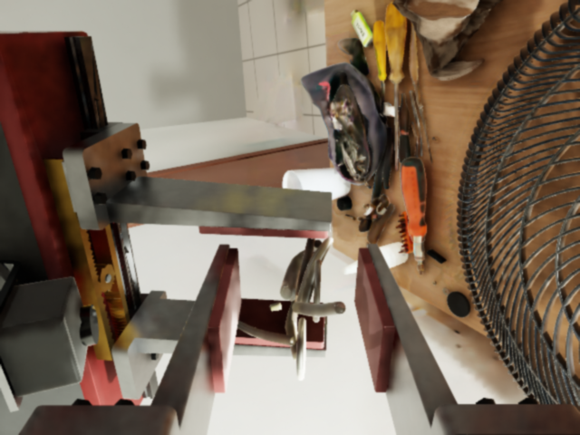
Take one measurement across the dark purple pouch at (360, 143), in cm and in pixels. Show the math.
Actual size ≈ 24.0 cm
Edges: (331, 65), (379, 195)
Apparent size = √((379 − 331)² + (195 − 65)²) = 139 px
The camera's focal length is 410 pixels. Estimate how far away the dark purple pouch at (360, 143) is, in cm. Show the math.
Depth = focal length × actual size / apparent size = 410 × 24.0 / 139 = 70.8 cm
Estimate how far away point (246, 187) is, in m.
0.147
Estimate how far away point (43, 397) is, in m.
0.159
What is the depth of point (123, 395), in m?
0.157
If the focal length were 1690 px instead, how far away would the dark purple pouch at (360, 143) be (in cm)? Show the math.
Depth = focal length × actual size / apparent size = 1690 × 24.0 / 139 = 291.8 cm
